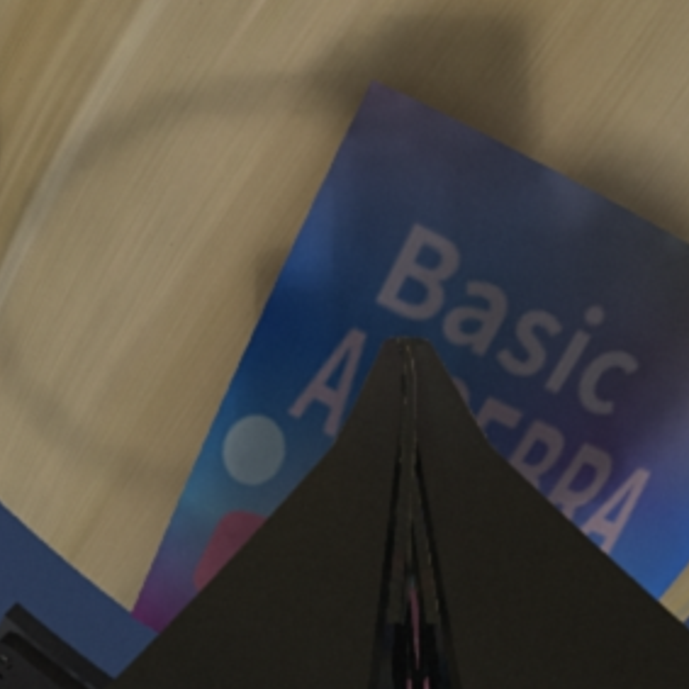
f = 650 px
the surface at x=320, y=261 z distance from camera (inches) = 7
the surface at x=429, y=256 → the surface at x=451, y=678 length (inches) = 5
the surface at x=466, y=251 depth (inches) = 6
